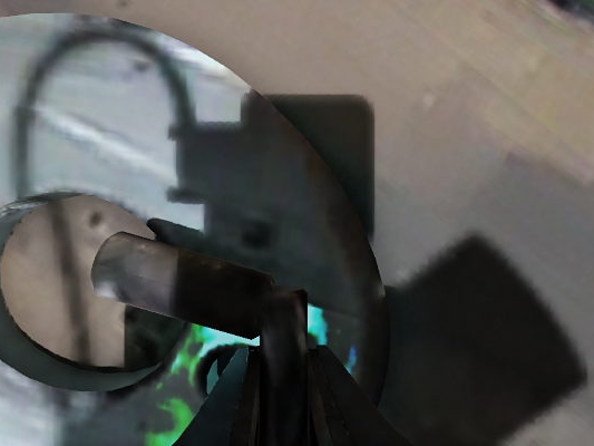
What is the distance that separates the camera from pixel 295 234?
117 millimetres

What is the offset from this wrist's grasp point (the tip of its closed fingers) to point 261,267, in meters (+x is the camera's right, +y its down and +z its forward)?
(-0.007, -0.022, 0.023)

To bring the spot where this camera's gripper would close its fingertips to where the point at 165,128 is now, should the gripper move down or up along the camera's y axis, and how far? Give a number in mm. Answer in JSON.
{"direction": "up", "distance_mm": 64}

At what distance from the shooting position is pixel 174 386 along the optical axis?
11.7 cm

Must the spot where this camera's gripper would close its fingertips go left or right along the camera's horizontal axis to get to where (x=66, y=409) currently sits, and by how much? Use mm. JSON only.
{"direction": "left", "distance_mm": 67}

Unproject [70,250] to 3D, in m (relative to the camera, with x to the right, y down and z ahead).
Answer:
(-0.079, 0.010, 0.134)

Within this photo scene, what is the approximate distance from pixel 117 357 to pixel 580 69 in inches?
7.25

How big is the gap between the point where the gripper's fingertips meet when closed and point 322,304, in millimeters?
27

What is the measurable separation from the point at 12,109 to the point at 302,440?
127mm

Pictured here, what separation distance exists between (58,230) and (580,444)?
19.0 cm

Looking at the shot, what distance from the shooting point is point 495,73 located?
0.440ft

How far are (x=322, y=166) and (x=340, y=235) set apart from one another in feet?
0.070

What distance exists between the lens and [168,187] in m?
0.118

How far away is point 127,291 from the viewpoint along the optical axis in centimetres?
8.4

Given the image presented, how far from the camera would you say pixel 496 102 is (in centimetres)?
13.4

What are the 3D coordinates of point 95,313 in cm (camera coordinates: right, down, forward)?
(-7.0, 3.2, 13.3)

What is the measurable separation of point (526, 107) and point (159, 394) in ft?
0.491

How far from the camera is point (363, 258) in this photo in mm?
117

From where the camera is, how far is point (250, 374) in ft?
0.257

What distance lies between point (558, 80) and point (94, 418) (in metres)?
0.184

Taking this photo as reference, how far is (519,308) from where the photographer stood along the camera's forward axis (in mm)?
133

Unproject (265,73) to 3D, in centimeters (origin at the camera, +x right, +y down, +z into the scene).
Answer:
(-1.1, -5.2, 13.4)
